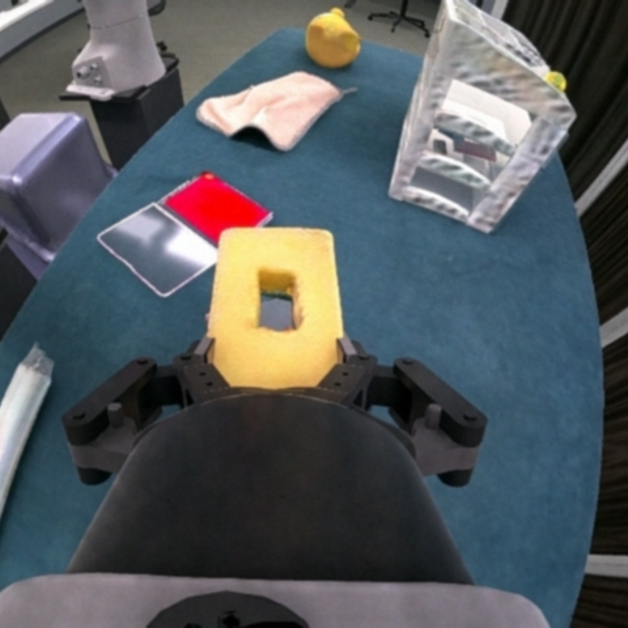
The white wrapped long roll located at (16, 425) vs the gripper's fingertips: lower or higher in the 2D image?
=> lower
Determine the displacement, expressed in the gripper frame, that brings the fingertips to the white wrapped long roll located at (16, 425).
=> 9.5 inches left / 3.9 inches down / 1.8 inches forward
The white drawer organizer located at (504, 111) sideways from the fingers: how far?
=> 9.4 inches right
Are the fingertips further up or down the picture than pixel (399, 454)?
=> up
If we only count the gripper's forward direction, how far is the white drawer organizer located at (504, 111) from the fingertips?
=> 6.0 inches
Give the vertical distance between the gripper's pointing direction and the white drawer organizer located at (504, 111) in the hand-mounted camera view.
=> 7.8 inches up
